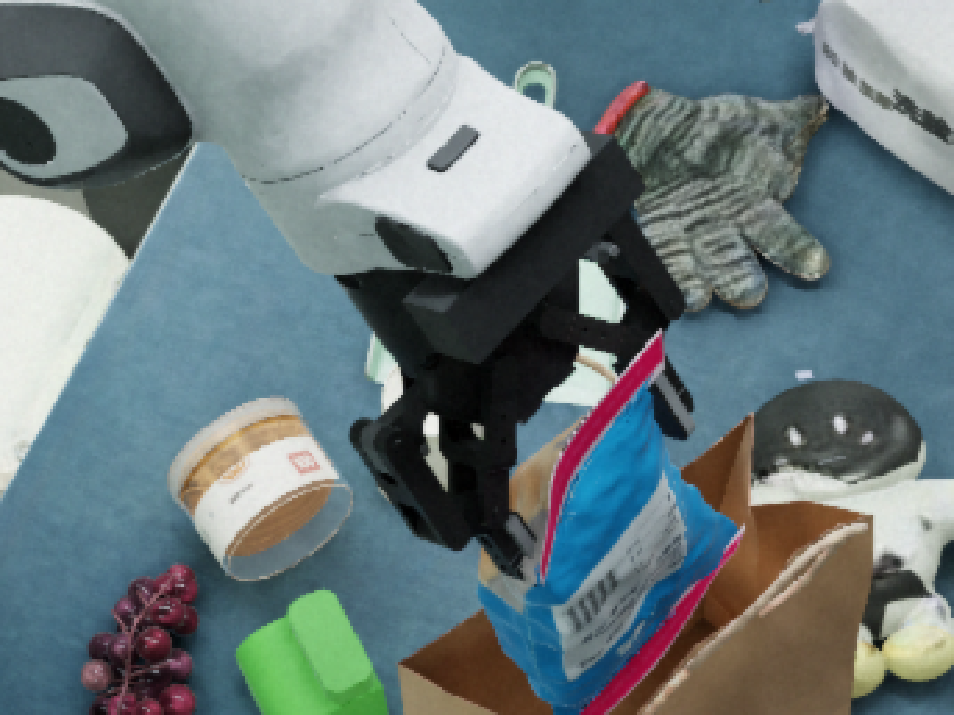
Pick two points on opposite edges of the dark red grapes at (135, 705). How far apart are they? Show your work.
Actual span ≈ 5.7 cm
Edge pixels: (91, 705), (196, 705)
Span in the image = 196 − 91 = 105 px
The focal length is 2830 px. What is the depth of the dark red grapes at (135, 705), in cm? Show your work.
Distance from the camera = focal length × actual span / span in the image = 2830 × 5.7 / 105 = 153.6 cm
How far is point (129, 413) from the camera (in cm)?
161.8
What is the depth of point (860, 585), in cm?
130.9
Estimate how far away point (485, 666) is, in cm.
131.9
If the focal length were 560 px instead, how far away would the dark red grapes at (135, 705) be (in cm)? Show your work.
Distance from the camera = focal length × actual span / span in the image = 560 × 5.7 / 105 = 30.4 cm
